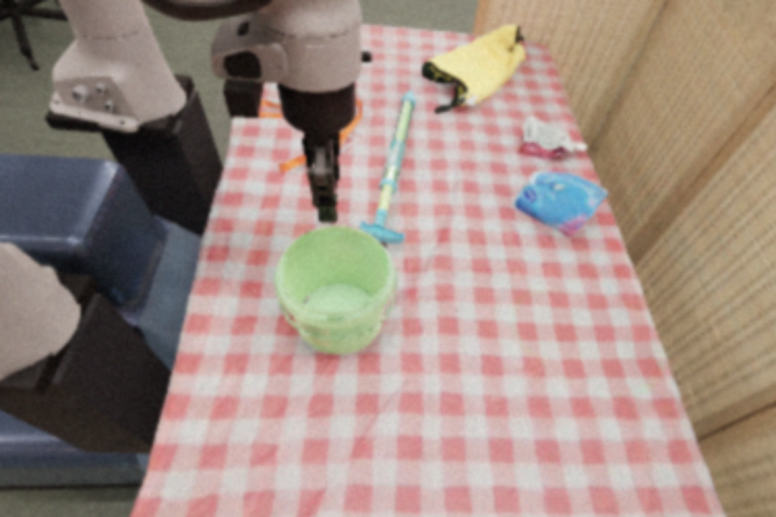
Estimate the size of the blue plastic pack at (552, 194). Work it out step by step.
Physical size ~ 12.5 cm
Edge pixels: (528, 181), (591, 216)
Size in the image = sqrt((591 - 528)**2 + (216 - 181)**2) = 72 px
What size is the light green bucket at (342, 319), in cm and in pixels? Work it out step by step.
Physical size ~ 16.5 cm
Edge pixels: (292, 242), (380, 329)
Size in the image = sqrt((380 - 292)**2 + (329 - 242)**2) = 124 px
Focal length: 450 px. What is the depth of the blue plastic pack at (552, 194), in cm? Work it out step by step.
Depth = focal length * physical size / size in the image = 450 * 12.5 / 72 = 78.1 cm
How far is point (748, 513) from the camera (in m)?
0.856
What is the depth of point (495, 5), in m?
1.109
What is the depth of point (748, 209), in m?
0.844
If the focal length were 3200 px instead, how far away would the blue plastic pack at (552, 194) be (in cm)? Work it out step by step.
Depth = focal length * physical size / size in the image = 3200 * 12.5 / 72 = 555.6 cm
